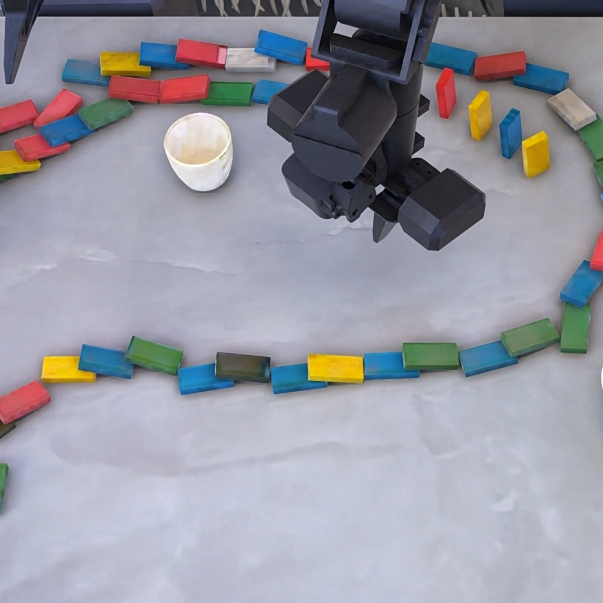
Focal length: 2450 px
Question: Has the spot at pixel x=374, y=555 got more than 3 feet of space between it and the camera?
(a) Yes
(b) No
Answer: a

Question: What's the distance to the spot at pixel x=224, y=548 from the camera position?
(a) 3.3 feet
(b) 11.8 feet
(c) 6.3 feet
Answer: c

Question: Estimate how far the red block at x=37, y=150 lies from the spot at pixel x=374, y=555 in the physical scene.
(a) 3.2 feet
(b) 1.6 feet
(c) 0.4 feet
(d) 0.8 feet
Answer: b

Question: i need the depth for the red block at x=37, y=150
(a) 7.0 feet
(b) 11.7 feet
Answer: a

